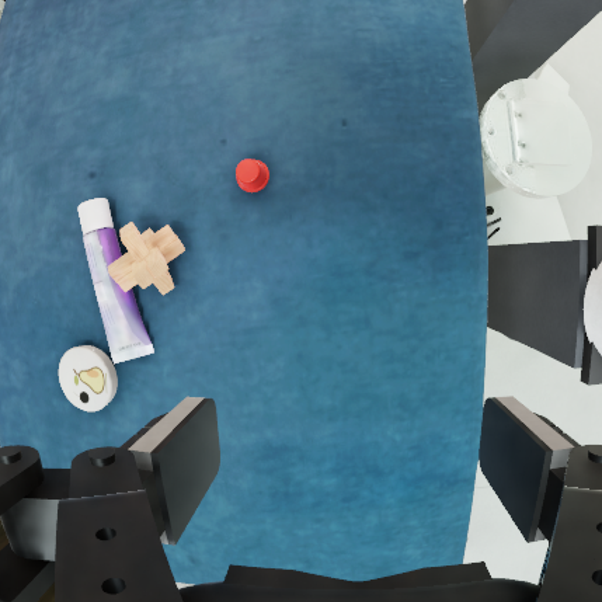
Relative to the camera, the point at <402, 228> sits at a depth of 38 centimetres.
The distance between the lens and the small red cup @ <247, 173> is 37 centimetres.
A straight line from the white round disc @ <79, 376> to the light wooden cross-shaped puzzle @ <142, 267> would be 16 centimetres long.
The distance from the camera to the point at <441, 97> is 37 centimetres.
